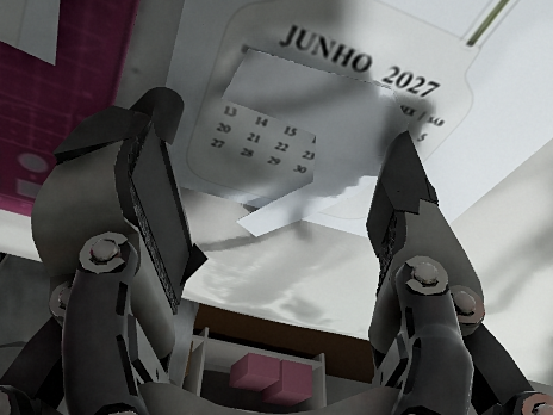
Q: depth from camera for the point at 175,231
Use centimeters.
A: About 11.9 cm.
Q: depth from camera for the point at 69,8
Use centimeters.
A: About 10.5 cm.
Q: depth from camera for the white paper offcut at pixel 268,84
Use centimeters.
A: About 11.3 cm.
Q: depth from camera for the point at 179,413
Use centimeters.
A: About 6.8 cm.
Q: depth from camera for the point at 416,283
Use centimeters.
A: About 8.3 cm.
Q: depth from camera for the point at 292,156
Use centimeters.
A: About 13.9 cm.
